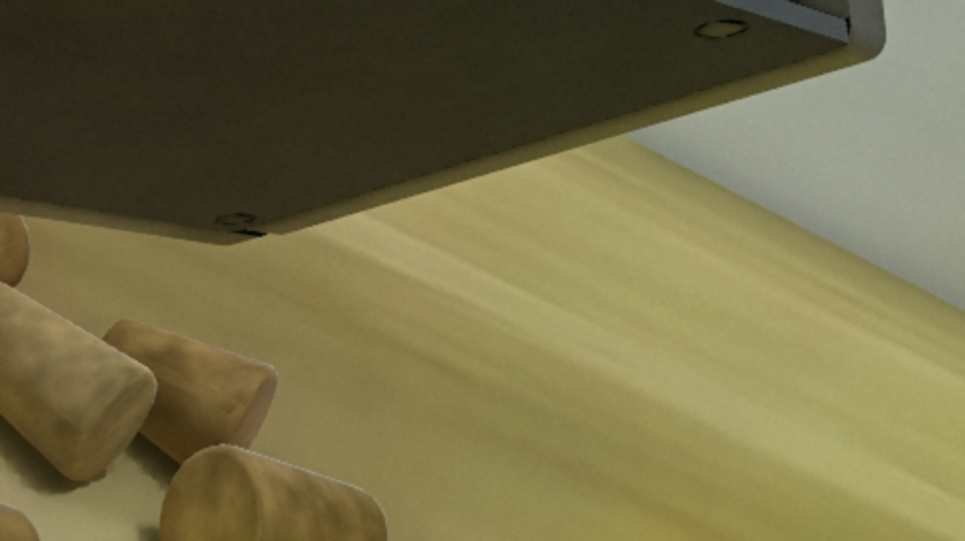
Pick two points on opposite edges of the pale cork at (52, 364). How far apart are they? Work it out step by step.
Real span ≈ 1.8 cm
Endpoints: (2, 417), (84, 332)
Span in the image = sqrt((84 - 2)^2 + (417 - 332)^2) = 118 px
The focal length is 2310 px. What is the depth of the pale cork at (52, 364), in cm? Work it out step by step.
Depth = focal length * real span / span in the image = 2310 * 1.8 / 118 = 35.2 cm
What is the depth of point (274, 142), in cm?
21.2
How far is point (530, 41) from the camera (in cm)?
18.7
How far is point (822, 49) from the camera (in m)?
0.194
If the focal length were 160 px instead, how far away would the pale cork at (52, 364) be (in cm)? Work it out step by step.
Depth = focal length * real span / span in the image = 160 * 1.8 / 118 = 2.4 cm
